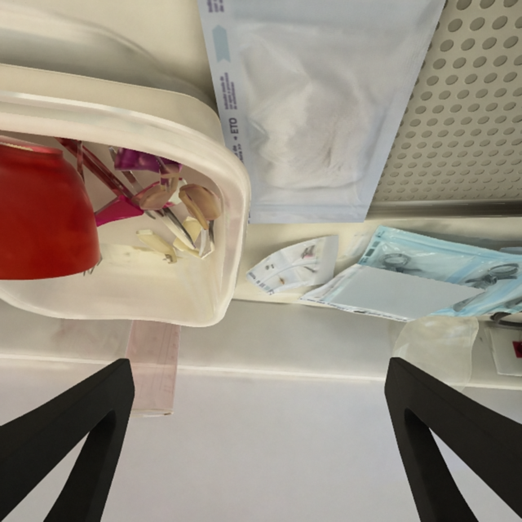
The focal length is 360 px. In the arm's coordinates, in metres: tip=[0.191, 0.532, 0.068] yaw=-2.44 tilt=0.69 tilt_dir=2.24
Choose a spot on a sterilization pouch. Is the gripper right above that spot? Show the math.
Sterilization pouch: pixel (406, 301)
Going straight down, the gripper lands at: (266, 66)
Gap right in the image ≈ 0.187 m
Gap up in the image ≈ -0.321 m
Image right, in the arm's axes = (cos(yaw), sin(yaw)) = (cos(-2.44), sin(-2.44)) = (-0.764, -0.645)
Image up, in the arm's axes = (-sin(yaw), cos(yaw)) = (0.645, -0.764)
Move = gap right × image right + gap up × image up = 0.187 × (-0.764, -0.645) + (-0.321) × (0.645, -0.764) = (-0.350, 0.125) m
Target = tip + move = (0.191, 0.532) + (-0.350, 0.125) = (-0.159, 0.657) m
Distance to move = √((-0.350)² + 0.125²) = 0.372 m
Lined up (within 0.02 m)? 0.372 ≥ 0.02, so no
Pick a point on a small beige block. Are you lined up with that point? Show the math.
Small beige block: pixel (189, 226)
Going straight down, the gripper lands at: (266, 66)
Gap right in the image ≈ -0.065 m
Gap up in the image ≈ -0.154 m
Image right, in the arm's axes = (cos(yaw), sin(yaw)) = (cos(-2.44), sin(-2.44)) = (-0.764, -0.645)
Image up, in the arm's axes = (-sin(yaw), cos(yaw)) = (0.645, -0.764)
Move = gap right × image right + gap up × image up = -0.065 × (-0.764, -0.645) + (-0.154) × (0.645, -0.764) = (-0.050, 0.160) m
Target = tip + move = (0.191, 0.532) + (-0.050, 0.160) = (0.141, 0.692) m
Distance to move = √((-0.050)² + 0.160²) = 0.168 m
Lined up (within 0.02 m)? 0.168 ≥ 0.02, so no
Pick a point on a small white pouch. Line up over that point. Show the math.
Small white pouch: pixel (292, 259)
Going straight down, the gripper lands at: (266, 66)
Gap right in the image ≈ 0.033 m
Gap up in the image ≈ -0.239 m
Image right, in the arm's axes = (cos(yaw), sin(yaw)) = (cos(-2.44), sin(-2.44)) = (-0.764, -0.645)
Image up, in the arm's axes = (-sin(yaw), cos(yaw)) = (0.645, -0.764)
Move = gap right × image right + gap up × image up = 0.033 × (-0.764, -0.645) + (-0.239) × (0.645, -0.764) = (-0.179, 0.161) m
Target = tip + move = (0.191, 0.532) + (-0.179, 0.161) = (0.012, 0.693) m
Distance to move = √((-0.179)² + 0.161²) = 0.241 m
Lined up before the move (within 0.02 m)? 0.241 ≥ 0.02, so no
